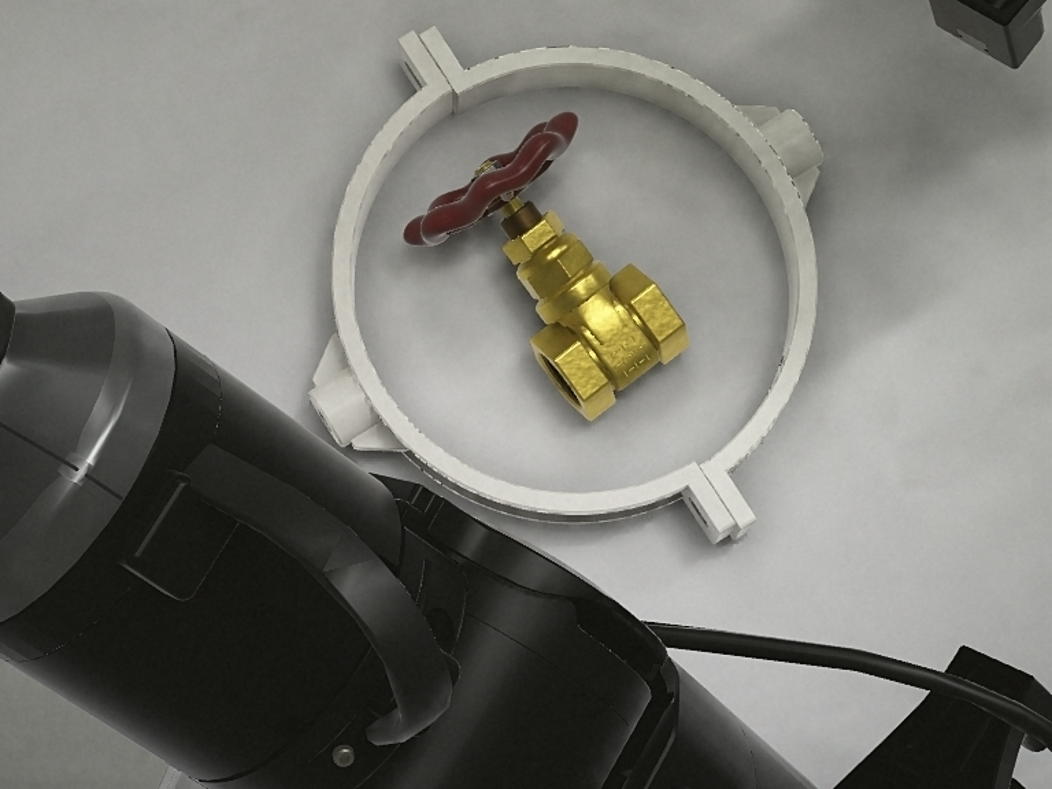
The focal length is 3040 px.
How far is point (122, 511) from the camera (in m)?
0.448
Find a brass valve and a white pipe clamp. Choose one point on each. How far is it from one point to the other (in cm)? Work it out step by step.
Brass valve: at (612, 321), depth ≈ 74.2 cm
White pipe clamp: at (340, 407), depth ≈ 74.3 cm
Offset in the image plane ≈ 7.0 cm
Depth offset = 74.3 - 74.2 = 0.1 cm
Total distance = sqrt(offset in the image plane^2 + depth offset^2) = sqrt(7.0^2 + 0.1^2) = 7.0 cm
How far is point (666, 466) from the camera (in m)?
0.761
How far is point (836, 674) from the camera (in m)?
0.752
